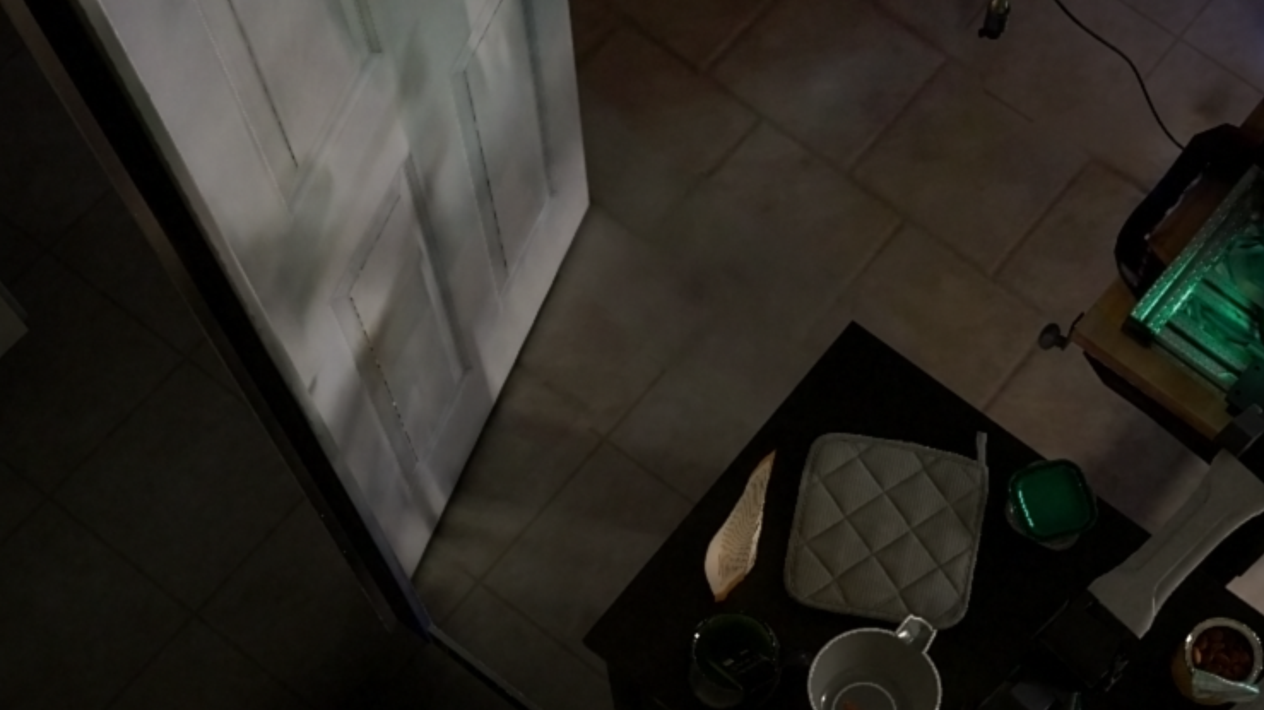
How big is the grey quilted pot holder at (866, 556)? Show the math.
Real size ≈ 20.9 cm
Edges: (797, 502), (979, 535)
Size in pixels = √((979 − 797)² + (535 − 502)²) = 185 px
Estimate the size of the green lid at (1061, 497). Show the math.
Real size ≈ 9.1 cm
Edges: (1014, 513), (1089, 488)
Size in pixels = √((1089 − 1014)² + (513 − 488)²) = 79 px
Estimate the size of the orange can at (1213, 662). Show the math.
Real size ≈ 9.9 cm
Edges: (1169, 662), (1261, 662)
Size in pixels = 1261 − 1169 = 92 px
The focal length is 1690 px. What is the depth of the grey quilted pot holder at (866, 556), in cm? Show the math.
Distance from the camera = focal length × real size / size in pixels = 1690 × 20.9 / 185 = 190.9 cm
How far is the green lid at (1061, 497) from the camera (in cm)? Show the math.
Distance from the camera = focal length × real size / size in pixels = 1690 × 9.1 / 79 = 194.7 cm
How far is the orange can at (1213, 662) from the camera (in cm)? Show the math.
Distance from the camera = focal length × real size / size in pixels = 1690 × 9.9 / 92 = 181.9 cm
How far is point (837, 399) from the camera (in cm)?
197.2
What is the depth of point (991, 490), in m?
1.947
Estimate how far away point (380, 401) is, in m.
2.227
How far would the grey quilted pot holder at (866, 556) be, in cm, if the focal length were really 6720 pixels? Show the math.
Distance from the camera = focal length × real size / size in pixels = 6720 × 20.9 / 185 = 759.2 cm
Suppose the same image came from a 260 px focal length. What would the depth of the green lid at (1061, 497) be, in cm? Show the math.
Distance from the camera = focal length × real size / size in pixels = 260 × 9.1 / 79 = 29.9 cm
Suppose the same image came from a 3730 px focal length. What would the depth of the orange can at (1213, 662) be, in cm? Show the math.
Distance from the camera = focal length × real size / size in pixels = 3730 × 9.9 / 92 = 401.4 cm
